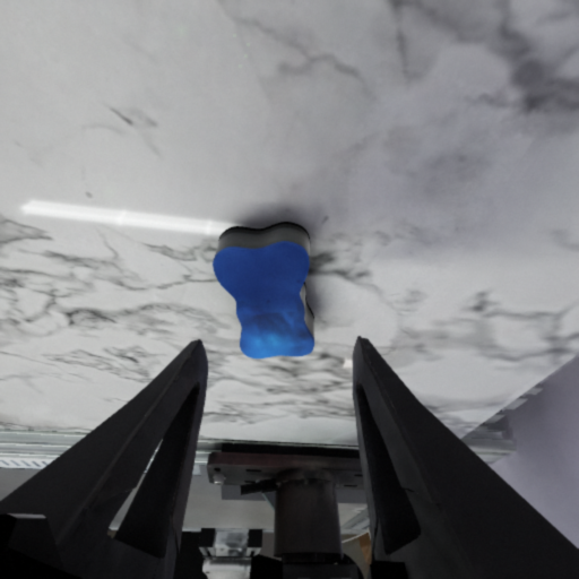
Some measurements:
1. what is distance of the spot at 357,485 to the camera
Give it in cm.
Its depth is about 30.7 centimetres.
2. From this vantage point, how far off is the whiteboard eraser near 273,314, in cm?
12.3 centimetres from the camera.
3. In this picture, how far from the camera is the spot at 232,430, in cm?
About 24.9 centimetres from the camera.
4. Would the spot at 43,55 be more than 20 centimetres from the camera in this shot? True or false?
False
